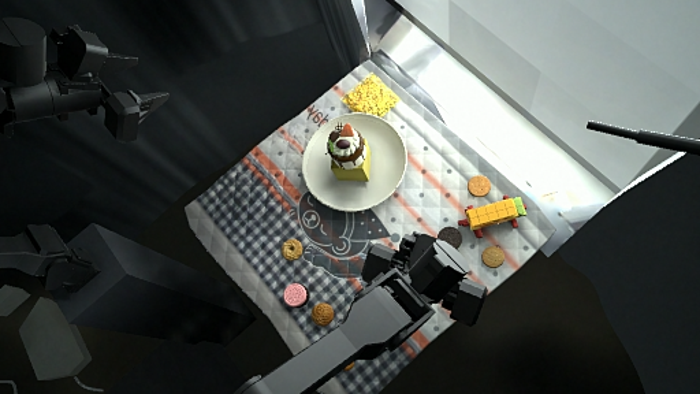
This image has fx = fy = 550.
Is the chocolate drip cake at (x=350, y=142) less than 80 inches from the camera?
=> yes
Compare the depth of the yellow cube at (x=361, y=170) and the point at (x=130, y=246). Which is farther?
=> the point at (x=130, y=246)
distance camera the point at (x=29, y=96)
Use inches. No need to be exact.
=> 27 inches
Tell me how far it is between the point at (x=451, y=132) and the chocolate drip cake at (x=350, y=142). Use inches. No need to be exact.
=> 9 inches
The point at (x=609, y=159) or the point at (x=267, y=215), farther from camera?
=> the point at (x=267, y=215)
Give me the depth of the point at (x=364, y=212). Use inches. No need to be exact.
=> 39 inches
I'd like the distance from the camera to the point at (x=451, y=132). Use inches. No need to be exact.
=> 40 inches
